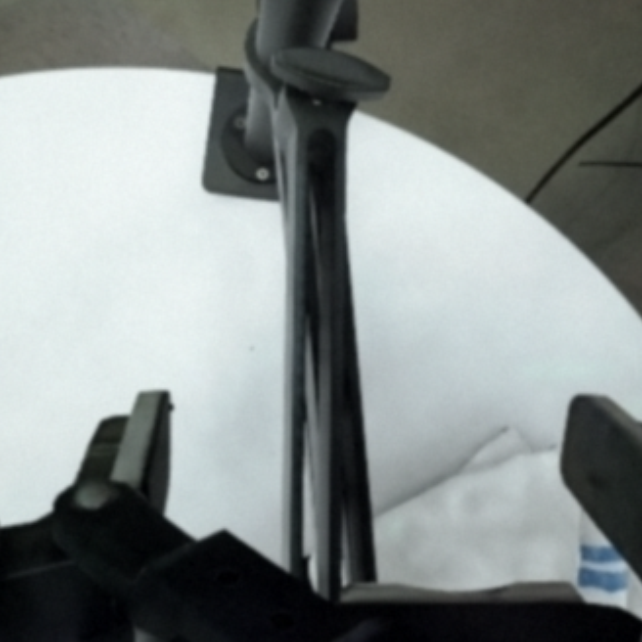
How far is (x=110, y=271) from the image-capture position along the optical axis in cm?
47.4

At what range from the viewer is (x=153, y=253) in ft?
1.565

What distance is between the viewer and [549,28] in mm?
1238

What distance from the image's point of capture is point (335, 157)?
24.6cm

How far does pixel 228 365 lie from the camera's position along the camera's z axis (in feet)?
1.594

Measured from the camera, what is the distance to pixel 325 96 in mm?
234

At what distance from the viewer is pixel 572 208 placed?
125.4cm

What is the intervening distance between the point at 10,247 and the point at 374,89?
0.327 m

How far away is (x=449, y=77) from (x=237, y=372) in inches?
35.44

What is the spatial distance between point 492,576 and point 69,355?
0.962 feet

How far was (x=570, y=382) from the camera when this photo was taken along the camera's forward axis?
1.695 feet

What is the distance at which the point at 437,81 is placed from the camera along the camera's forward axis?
3.992 ft

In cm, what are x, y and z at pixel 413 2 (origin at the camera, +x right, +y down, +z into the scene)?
(15.4, -54.2, 120.7)

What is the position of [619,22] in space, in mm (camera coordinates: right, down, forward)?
(510, -519, 1253)

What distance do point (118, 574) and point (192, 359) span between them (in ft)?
1.295

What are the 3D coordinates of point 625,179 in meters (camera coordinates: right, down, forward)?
(0.515, -0.248, 1.264)
